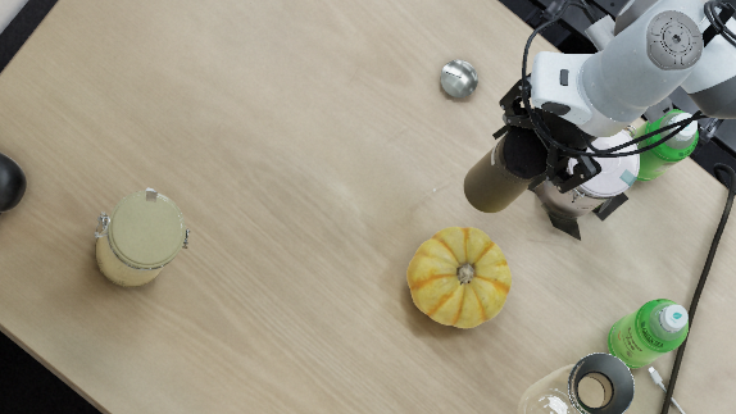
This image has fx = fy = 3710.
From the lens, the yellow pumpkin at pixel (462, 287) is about 4.6m away.
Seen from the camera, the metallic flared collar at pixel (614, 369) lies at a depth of 4.4m.
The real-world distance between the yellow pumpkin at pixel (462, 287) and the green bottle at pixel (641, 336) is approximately 0.2m.
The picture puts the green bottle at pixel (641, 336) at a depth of 4.5m.
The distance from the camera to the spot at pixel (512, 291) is 4.7m.
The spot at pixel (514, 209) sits 4.7m from the camera.
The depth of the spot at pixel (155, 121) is 4.6m.
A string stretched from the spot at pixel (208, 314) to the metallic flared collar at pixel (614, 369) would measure 0.5m.
